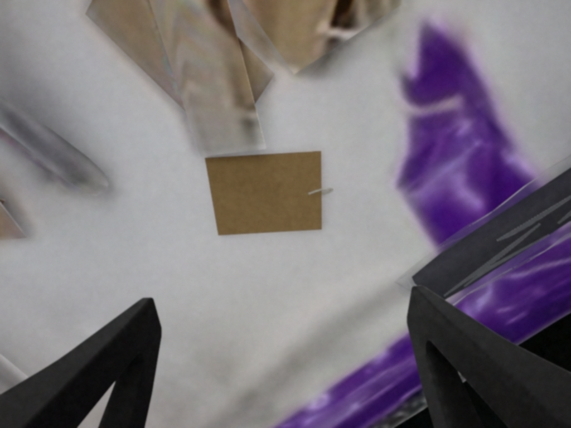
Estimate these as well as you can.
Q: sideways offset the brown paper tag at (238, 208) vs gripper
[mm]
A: left: 19 mm
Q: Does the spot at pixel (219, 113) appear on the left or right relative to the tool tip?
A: left
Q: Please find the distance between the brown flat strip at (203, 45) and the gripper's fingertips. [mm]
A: about 96 mm
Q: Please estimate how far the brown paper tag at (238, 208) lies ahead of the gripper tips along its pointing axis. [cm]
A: about 7.4 cm
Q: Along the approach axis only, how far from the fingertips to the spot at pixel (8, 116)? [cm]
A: about 6.2 cm
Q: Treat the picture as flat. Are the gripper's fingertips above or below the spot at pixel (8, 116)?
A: below
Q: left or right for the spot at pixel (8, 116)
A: left
